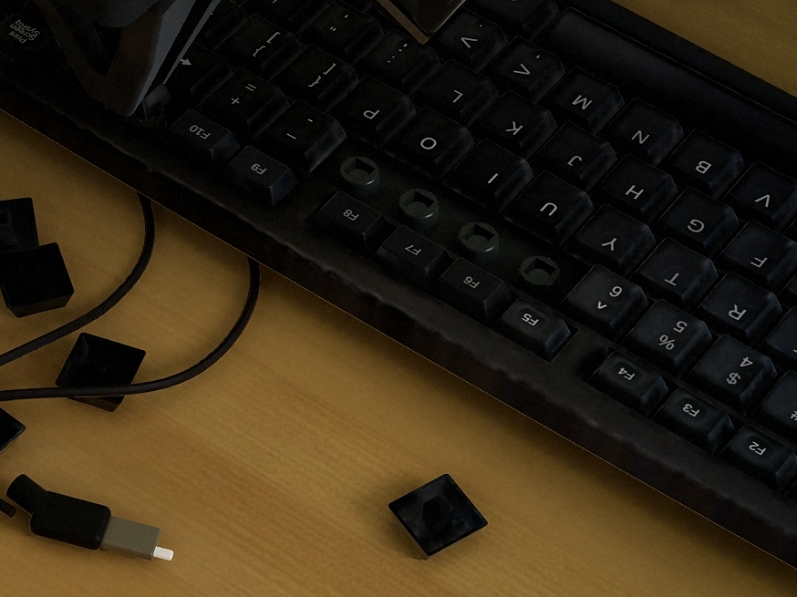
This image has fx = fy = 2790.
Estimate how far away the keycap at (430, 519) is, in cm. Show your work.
Actual size ~ 1.8 cm
Opposite edges: (404, 534), (468, 499)
Size in the image = sqrt((468 - 404)**2 + (534 - 499)**2) = 73 px
Distance from the camera = focal length * actual size / size in the image = 2790 * 1.8 / 73 = 68.8 cm
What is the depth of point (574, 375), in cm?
69.5
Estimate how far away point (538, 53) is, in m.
0.76
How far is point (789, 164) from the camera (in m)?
0.74
